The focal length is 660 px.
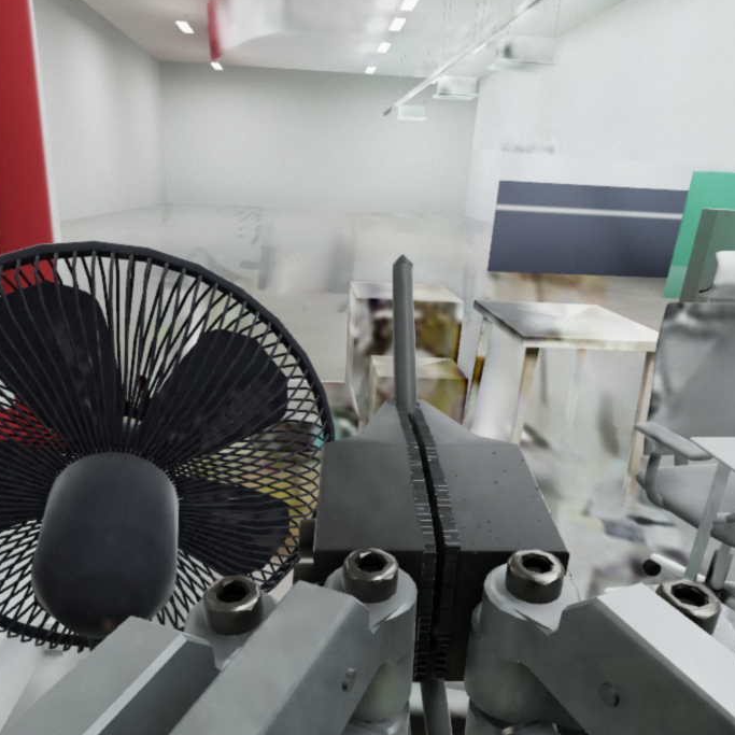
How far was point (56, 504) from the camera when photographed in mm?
548

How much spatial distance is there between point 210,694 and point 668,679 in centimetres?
3.2

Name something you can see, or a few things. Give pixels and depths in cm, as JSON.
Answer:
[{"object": "standing fan", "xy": [98, 545], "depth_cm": 49.0}]

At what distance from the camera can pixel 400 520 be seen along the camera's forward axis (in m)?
0.07

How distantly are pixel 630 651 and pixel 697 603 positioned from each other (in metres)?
0.01

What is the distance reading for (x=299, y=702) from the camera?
0.04 m

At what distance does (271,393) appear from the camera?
0.71 meters

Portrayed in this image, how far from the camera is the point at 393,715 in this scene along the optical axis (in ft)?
0.21

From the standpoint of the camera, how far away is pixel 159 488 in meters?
0.60

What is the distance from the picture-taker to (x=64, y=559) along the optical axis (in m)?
0.48

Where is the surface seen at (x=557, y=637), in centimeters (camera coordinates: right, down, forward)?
(1.6, 2.4, 5.4)

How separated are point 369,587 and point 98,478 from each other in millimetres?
567

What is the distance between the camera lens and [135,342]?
0.72 meters

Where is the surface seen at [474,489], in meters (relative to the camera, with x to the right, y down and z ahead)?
(0.013, 0.016, 0.081)
